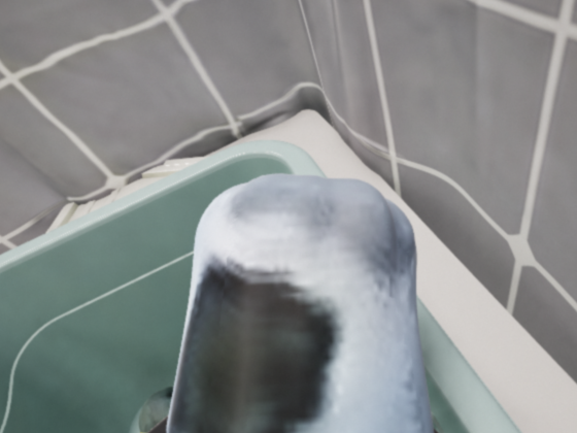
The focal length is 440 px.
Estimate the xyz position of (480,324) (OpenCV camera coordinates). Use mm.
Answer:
(145, 81, 329)

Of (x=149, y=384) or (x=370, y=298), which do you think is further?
(x=149, y=384)

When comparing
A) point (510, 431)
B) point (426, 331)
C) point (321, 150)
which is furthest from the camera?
point (321, 150)

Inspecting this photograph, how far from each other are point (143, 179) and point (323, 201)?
0.508 metres

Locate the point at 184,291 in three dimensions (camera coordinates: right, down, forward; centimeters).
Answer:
(-7.0, 5.0, 29.6)

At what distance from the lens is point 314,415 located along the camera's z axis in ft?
0.241

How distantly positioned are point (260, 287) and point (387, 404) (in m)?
0.031

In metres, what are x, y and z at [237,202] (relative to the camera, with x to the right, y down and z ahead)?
(-0.011, -0.003, 0.091)

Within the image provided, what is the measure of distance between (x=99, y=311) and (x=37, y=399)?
6.0cm

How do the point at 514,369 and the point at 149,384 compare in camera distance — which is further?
the point at 149,384

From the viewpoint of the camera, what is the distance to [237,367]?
0.254 ft

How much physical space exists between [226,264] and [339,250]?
23 mm

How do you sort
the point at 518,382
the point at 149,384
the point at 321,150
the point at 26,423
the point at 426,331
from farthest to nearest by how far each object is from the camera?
the point at 321,150
the point at 149,384
the point at 518,382
the point at 26,423
the point at 426,331

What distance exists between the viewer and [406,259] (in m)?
0.094

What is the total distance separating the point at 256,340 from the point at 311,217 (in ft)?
0.084

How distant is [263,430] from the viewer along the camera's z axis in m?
0.073

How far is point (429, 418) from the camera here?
0.086 m

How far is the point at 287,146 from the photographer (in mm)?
244

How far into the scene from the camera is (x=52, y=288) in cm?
26.1

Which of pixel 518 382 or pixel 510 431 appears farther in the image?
pixel 518 382

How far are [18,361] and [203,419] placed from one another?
0.237 metres

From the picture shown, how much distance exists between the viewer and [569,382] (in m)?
0.286

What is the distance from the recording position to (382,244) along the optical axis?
0.086 m
